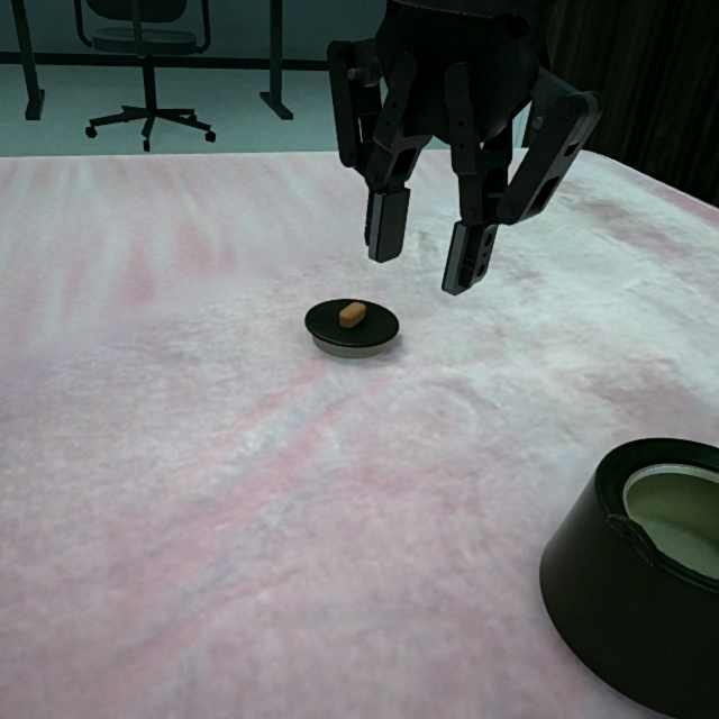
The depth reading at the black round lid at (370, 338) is 39.6 centimeters.
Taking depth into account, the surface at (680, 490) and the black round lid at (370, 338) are 18.6 centimeters apart.
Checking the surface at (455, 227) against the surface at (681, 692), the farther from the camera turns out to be the surface at (455, 227).
